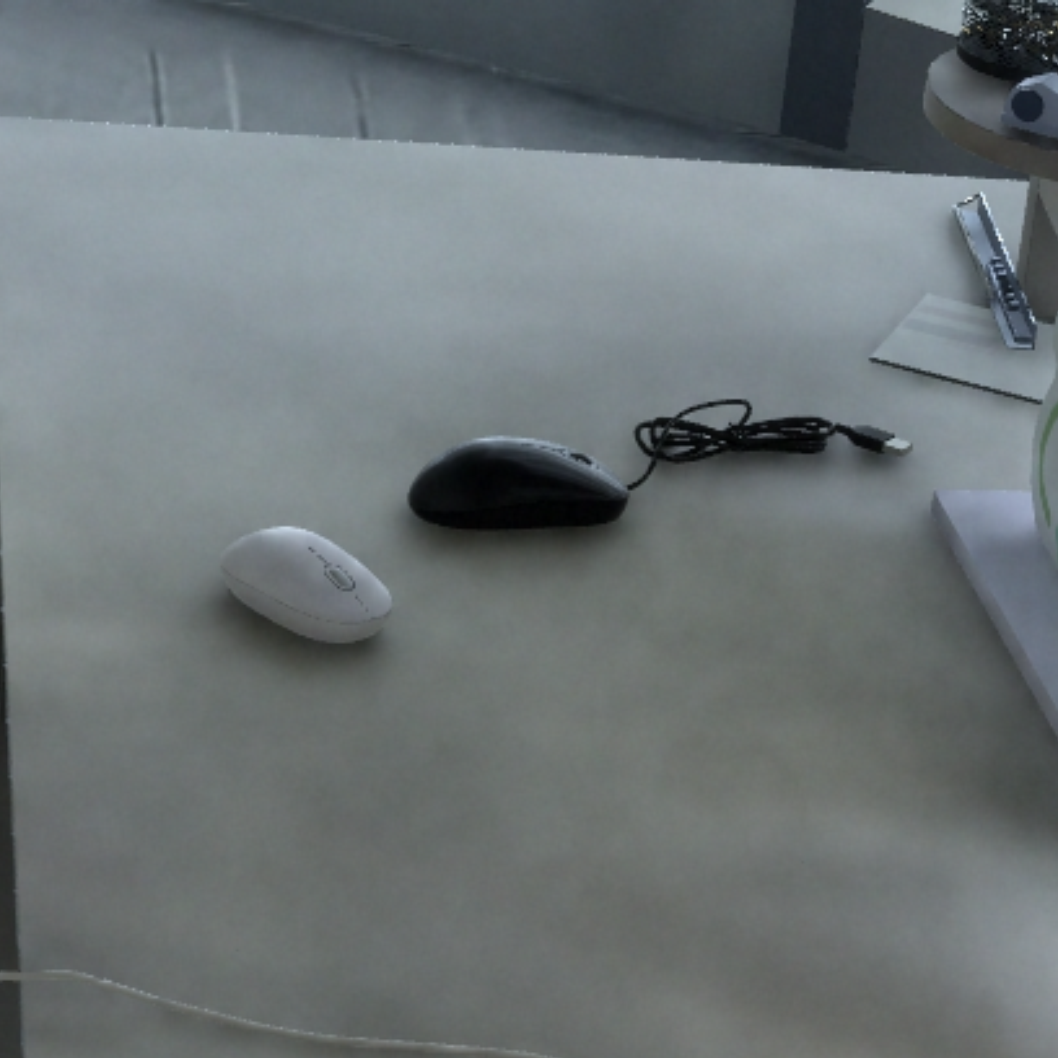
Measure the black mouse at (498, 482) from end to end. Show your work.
Real size ≈ 11.0 cm
Endpoints: (410, 487), (619, 477)
Size in pixels = √((619 − 410)² + (487 − 477)²) = 209 px
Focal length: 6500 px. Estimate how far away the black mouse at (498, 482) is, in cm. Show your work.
Depth = focal length × real size / size in pixels = 6500 × 11.0 / 209 = 342.1 cm
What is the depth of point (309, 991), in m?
2.86
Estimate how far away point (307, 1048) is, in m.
2.81
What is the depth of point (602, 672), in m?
3.18
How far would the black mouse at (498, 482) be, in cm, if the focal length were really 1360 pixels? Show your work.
Depth = focal length × real size / size in pixels = 1360 × 11.0 / 209 = 71.6 cm
